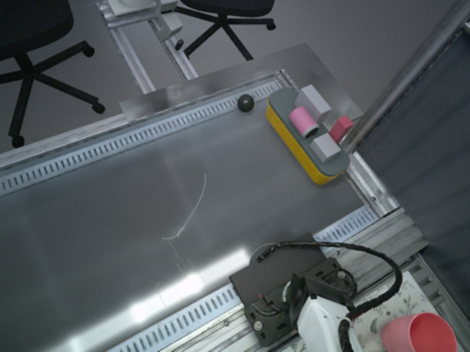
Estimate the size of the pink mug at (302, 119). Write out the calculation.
Physical size ≈ 6.5 cm
Endpoints: (294, 109), (313, 134)
Size in the image = √((313 − 294)² + (134 − 109)²) = 31 px
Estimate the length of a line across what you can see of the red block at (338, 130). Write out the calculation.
Physical size ≈ 5.4 cm
Endpoints: (332, 139), (348, 118)
Size in the image = √((348 − 332)² + (139 − 118)²) = 26 px
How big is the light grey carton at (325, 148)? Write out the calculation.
Physical size ≈ 5.3 cm
Endpoints: (317, 137), (333, 158)
Size in the image = √((333 − 317)² + (158 − 137)²) = 26 px
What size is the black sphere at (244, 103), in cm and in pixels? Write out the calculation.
Physical size ≈ 4.0 cm
Endpoints: (239, 109), (252, 97)
Size in the image = √((252 − 239)² + (109 − 97)²) = 18 px
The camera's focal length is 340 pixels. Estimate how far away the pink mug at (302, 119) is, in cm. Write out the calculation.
Distance from the camera = focal length × physical size / size in the image = 340 × 6.5 / 31 = 71.3 cm
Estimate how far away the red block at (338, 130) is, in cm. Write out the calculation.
Distance from the camera = focal length × physical size / size in the image = 340 × 5.4 / 26 = 70.6 cm
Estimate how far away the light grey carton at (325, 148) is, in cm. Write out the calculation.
Distance from the camera = focal length × physical size / size in the image = 340 × 5.3 / 26 = 69.3 cm
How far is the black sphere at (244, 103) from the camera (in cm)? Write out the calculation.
Distance from the camera = focal length × physical size / size in the image = 340 × 4.0 / 18 = 75.6 cm
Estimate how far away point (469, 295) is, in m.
0.669
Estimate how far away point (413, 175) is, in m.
0.673
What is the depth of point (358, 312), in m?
0.412
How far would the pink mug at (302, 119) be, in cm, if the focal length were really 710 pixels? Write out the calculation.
Distance from the camera = focal length × physical size / size in the image = 710 × 6.5 / 31 = 148.9 cm
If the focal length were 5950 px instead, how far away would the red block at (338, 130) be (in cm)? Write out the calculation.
Distance from the camera = focal length × physical size / size in the image = 5950 × 5.4 / 26 = 1235.8 cm
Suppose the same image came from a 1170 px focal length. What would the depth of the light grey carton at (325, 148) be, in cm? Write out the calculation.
Distance from the camera = focal length × physical size / size in the image = 1170 × 5.3 / 26 = 238.5 cm
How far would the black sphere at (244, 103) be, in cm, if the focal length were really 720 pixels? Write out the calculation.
Distance from the camera = focal length × physical size / size in the image = 720 × 4.0 / 18 = 160.0 cm
